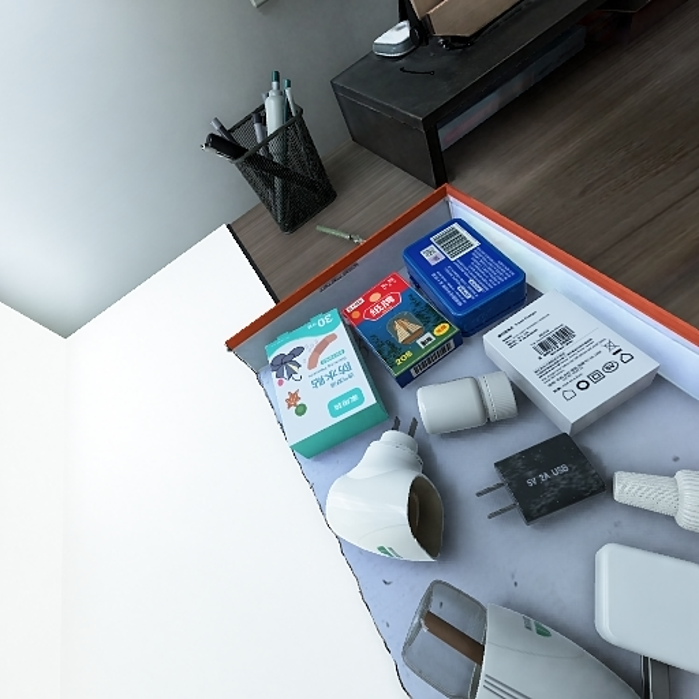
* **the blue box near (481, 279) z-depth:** 26.4 cm
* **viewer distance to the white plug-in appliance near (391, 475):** 19.8 cm
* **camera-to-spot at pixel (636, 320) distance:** 20.8 cm
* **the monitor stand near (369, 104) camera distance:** 38.8 cm
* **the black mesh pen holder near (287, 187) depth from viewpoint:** 40.0 cm
